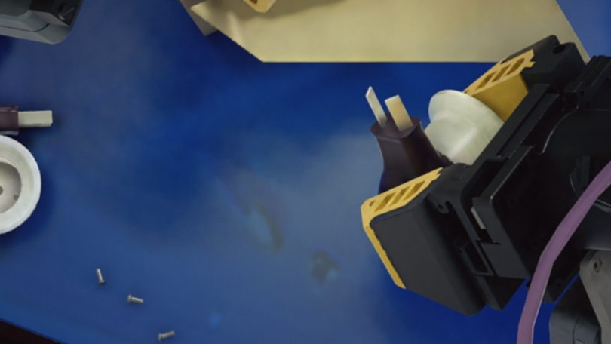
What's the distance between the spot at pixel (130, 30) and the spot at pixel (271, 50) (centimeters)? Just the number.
14
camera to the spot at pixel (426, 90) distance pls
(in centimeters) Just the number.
139
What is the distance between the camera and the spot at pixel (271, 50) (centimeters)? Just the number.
128
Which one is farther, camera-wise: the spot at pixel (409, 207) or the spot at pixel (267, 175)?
spot at pixel (267, 175)
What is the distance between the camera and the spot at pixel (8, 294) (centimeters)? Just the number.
138
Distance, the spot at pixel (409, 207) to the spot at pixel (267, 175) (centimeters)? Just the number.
25
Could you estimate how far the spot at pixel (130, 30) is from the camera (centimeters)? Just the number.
140
